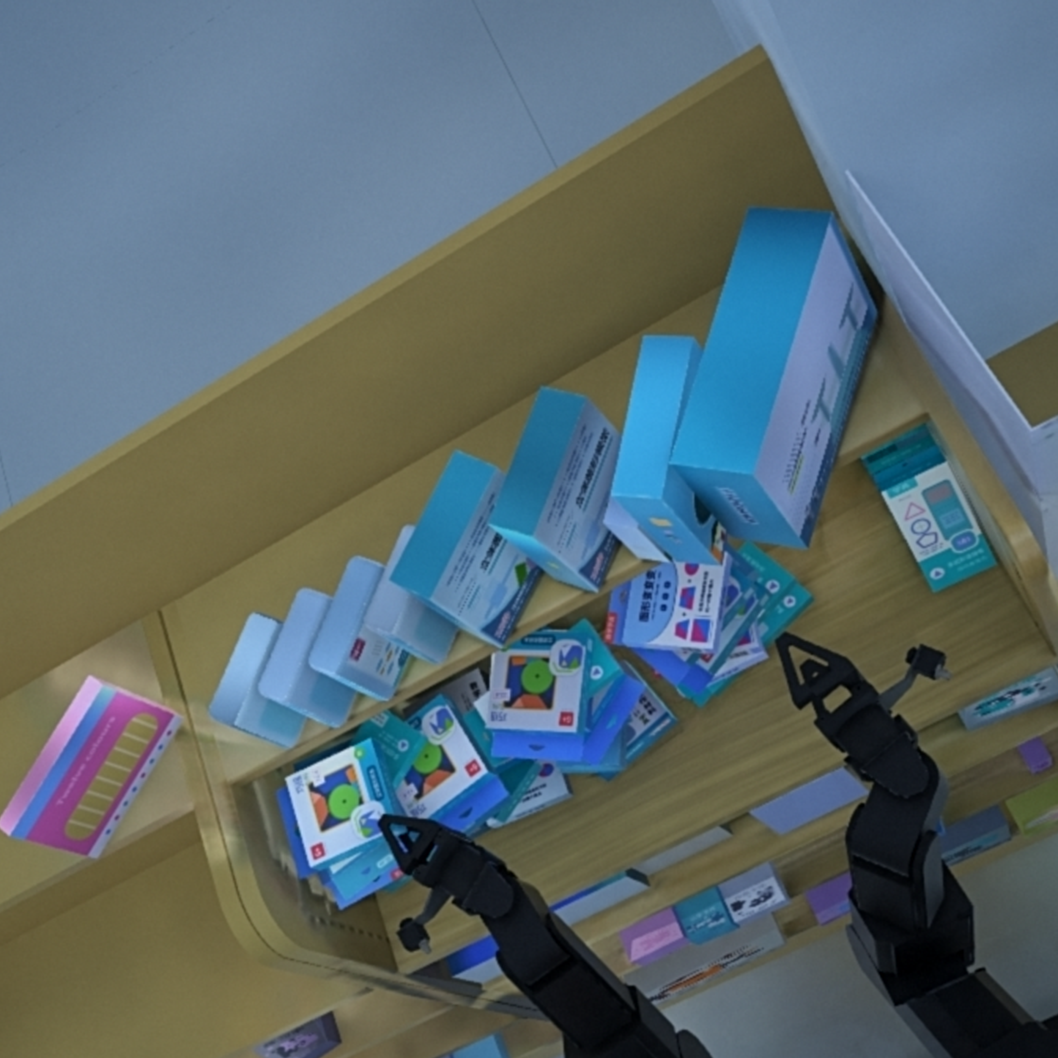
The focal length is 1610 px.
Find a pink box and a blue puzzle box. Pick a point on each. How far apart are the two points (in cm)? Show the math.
Pink box: pixel (49, 802), depth ≈ 184.5 cm
Blue puzzle box: pixel (332, 835), depth ≈ 187.0 cm
Difference in the image plane ≈ 32.7 cm
Depth difference = 187.0 - 184.5 = 2.5 cm
Distance = √(difference in the image plane² + depth difference²) = √(32.7² + 2.5²) = 32.8 cm
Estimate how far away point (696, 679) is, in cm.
191.4
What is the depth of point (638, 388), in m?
1.585
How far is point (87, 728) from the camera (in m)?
1.839
